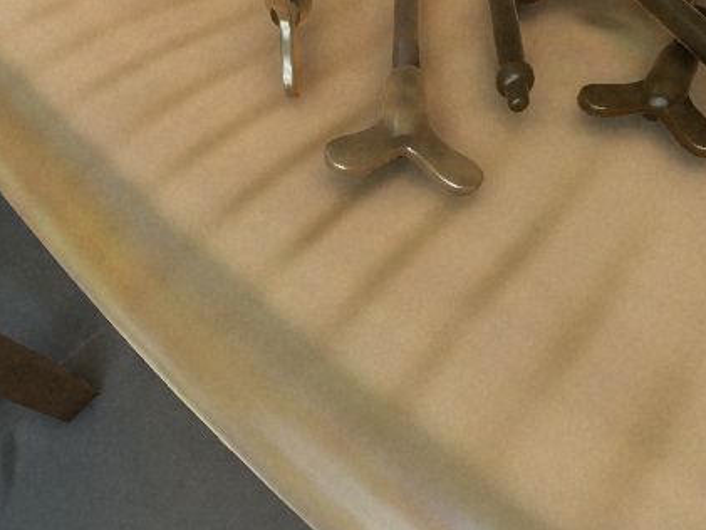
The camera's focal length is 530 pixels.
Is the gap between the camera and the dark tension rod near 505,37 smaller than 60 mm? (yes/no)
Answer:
No
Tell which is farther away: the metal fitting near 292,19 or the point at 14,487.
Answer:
The point at 14,487
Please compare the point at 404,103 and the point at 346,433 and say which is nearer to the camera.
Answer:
The point at 346,433
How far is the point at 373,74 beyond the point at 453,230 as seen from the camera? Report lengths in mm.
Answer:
30 mm
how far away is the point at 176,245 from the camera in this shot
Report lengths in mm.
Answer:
104 mm
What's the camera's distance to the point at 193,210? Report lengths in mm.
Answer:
107 mm
